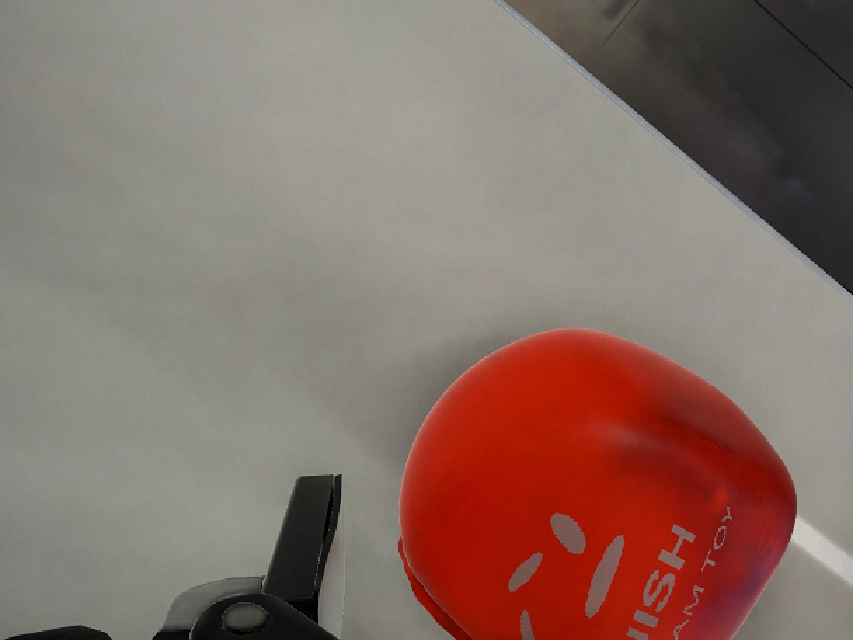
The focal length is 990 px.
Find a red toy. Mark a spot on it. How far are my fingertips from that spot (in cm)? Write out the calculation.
Where the fingertips would meet: pixel (597, 494), depth ≈ 17.0 cm
Red toy: pixel (554, 462), depth ≈ 13.6 cm
Ahead = object depth - fingertip depth = 13.6 - 17.0 = -3.4 cm
Right of the fingertips ≈ -1.0 cm
Down from the fingertips ≈ -1.0 cm
Straight-line distance = sqrt(ahead^2 + right^2 + down^2) = sqrt((-3.4)^2 + (-1.0)^2 + (-1.0)^2) = 3.7 cm
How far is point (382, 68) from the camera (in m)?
0.166
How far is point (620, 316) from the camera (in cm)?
18.0
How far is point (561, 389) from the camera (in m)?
0.139
